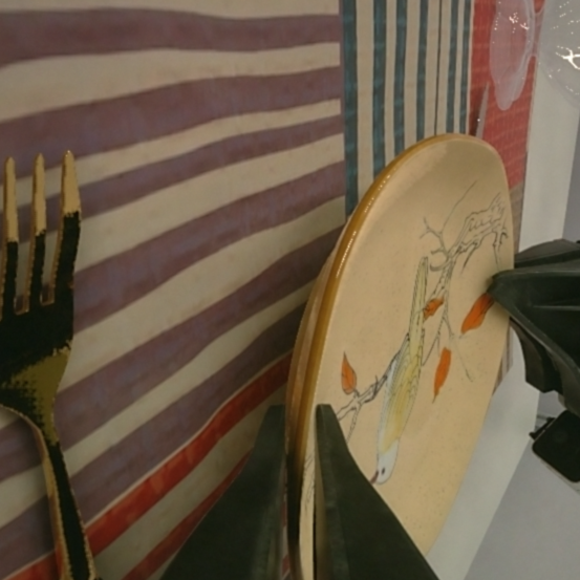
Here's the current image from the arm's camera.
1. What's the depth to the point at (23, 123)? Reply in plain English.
Seen from the camera, the point at (23, 123) lies at a depth of 11.1 centimeters.
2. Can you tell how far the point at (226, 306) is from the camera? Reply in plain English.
The point at (226, 306) is at a depth of 17.2 centimeters.
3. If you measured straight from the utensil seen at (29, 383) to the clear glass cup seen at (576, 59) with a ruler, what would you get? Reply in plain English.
A straight line from the utensil seen at (29, 383) to the clear glass cup seen at (576, 59) would be 33.4 centimeters long.
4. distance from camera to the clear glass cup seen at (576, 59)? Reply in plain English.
The clear glass cup seen at (576, 59) has a depth from the camera of 30.8 centimeters.
